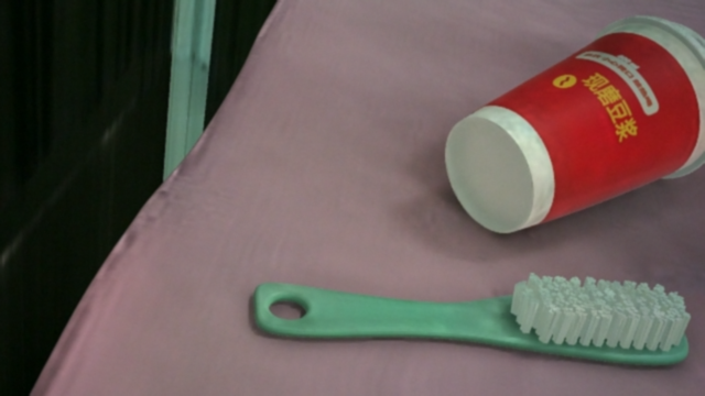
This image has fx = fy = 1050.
The range from the camera to point (657, 123) is 467mm.
The distance from the camera to point (544, 216) is 452mm.
The z-distance from the camera to the green brush seen at (496, 320) is 405mm.
Along the camera's viewing axis, point (531, 112) is 445mm out.
Of point (668, 72) and point (584, 337), the one nearer the lens is point (584, 337).
The Euclidean distance from the green brush seen at (496, 320) to point (632, 134) measures 115mm.
In this image, the depth of point (632, 134) is roughly 460mm.
Looking through the camera, point (662, 67) is about 475mm away.
